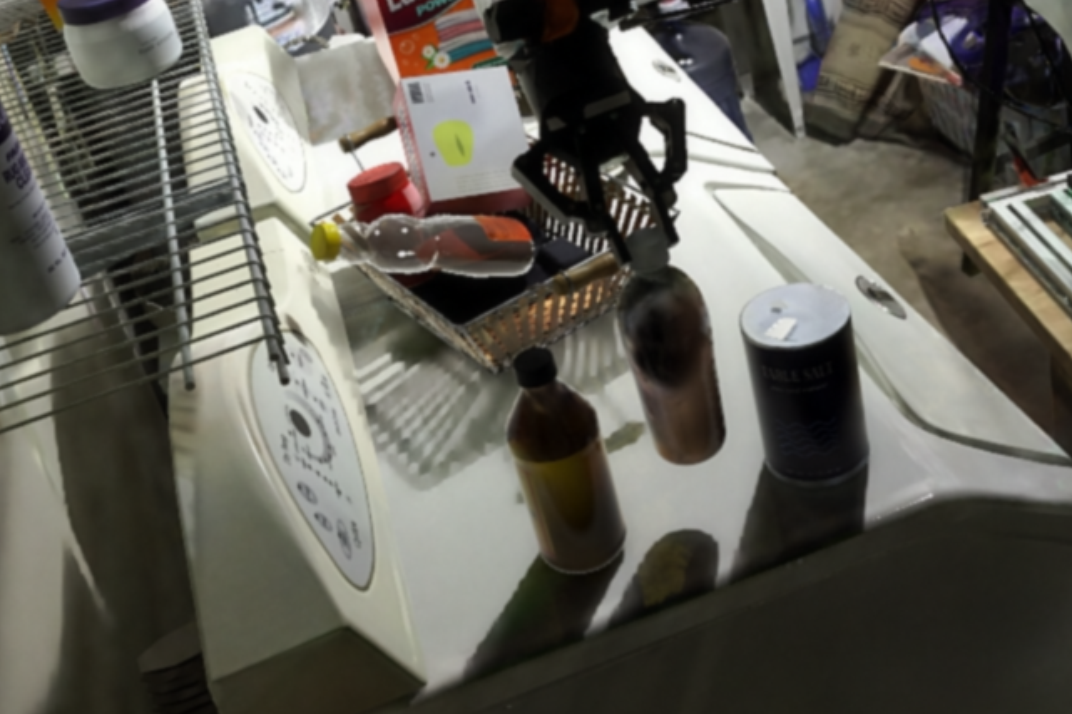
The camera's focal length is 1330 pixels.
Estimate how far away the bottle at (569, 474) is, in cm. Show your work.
Real size: about 6.8 cm
Edge pixels: (521, 489), (609, 463)
Size in the image = sqrt((609 - 521)^2 + (489 - 463)^2) = 92 px
Distance from the camera = focal length * real size / size in the image = 1330 * 6.8 / 92 = 98.3 cm
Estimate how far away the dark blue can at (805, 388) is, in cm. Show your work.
Real size: about 15.9 cm
Edge pixels: (790, 284), (819, 486)
Size in the image = sqrt((819 - 790)^2 + (486 - 284)^2) = 204 px
Distance from the camera = focal length * real size / size in the image = 1330 * 15.9 / 204 = 103.7 cm
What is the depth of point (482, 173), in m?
1.408
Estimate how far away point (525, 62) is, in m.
0.949
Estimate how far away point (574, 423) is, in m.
0.955
